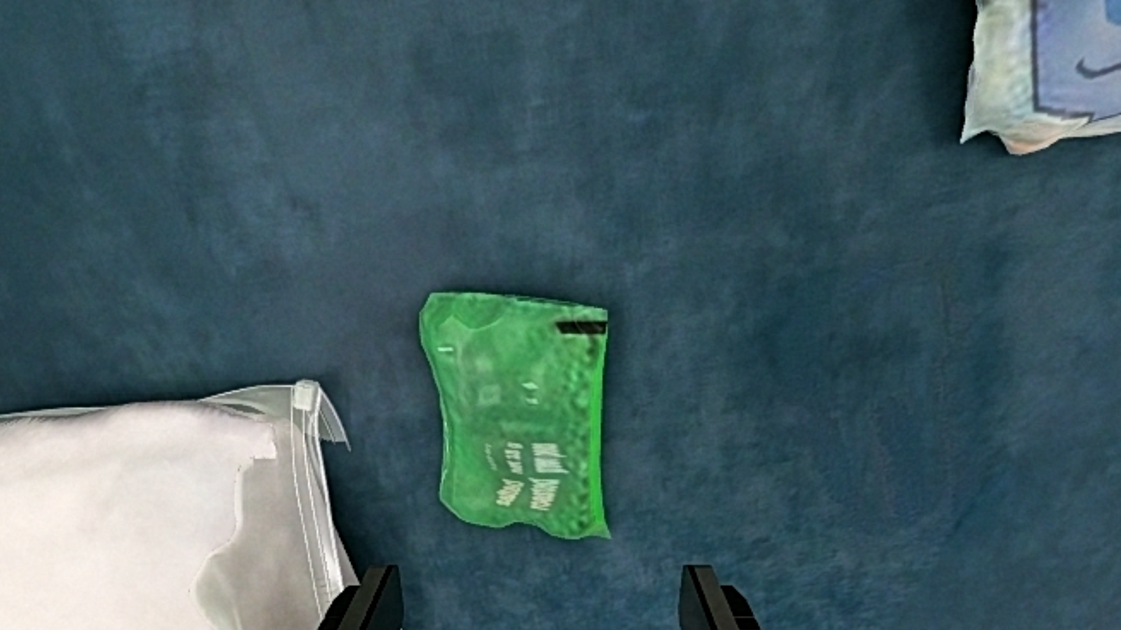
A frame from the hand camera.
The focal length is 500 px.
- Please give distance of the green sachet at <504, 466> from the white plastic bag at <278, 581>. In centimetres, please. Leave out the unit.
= 8.9
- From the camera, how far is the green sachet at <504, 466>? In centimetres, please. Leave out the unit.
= 18.8
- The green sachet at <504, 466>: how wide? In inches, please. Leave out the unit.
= 2.3
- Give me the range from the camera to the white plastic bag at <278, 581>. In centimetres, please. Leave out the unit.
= 17.7
